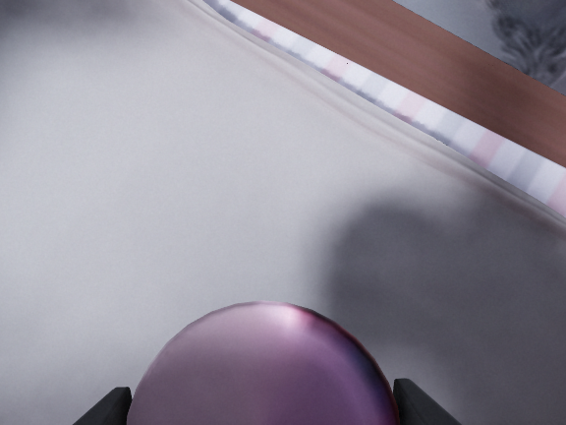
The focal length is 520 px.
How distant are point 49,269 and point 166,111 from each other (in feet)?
0.312

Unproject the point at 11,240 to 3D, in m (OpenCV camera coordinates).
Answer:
(-0.129, 0.013, 0.241)

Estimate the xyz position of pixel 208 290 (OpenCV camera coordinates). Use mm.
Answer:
(-35, 36, 239)

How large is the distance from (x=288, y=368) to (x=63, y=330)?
16.6cm

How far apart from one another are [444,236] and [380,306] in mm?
46

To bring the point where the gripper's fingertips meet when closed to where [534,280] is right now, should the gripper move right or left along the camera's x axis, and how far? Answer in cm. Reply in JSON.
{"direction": "right", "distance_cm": 12.2}

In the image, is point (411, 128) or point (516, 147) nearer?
point (411, 128)

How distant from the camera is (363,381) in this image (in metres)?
0.101

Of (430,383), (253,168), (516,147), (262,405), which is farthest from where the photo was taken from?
(516,147)

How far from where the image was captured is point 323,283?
0.241m

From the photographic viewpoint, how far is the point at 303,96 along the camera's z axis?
0.265 metres

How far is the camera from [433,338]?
0.237 m

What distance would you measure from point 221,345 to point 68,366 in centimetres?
15.6

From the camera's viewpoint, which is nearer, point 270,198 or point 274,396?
point 274,396

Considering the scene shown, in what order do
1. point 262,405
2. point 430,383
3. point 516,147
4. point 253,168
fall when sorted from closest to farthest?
point 262,405 → point 430,383 → point 253,168 → point 516,147

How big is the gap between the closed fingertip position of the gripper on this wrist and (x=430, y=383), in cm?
14.6

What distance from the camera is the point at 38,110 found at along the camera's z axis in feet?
0.853

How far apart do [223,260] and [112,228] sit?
0.056 meters

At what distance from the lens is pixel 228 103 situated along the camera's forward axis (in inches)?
10.39

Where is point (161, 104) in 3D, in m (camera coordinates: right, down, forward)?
(-0.062, -0.055, 0.262)

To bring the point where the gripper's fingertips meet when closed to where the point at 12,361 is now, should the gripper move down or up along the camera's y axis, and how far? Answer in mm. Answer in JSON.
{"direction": "down", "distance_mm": 26}

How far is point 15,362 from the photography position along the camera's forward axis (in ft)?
0.744

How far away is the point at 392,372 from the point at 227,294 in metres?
0.082

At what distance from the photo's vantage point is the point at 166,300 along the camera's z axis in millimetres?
237

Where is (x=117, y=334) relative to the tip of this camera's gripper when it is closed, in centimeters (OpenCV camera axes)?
(-7.1, 1.5, 12.4)

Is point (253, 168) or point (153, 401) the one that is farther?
point (253, 168)

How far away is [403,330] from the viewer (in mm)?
237
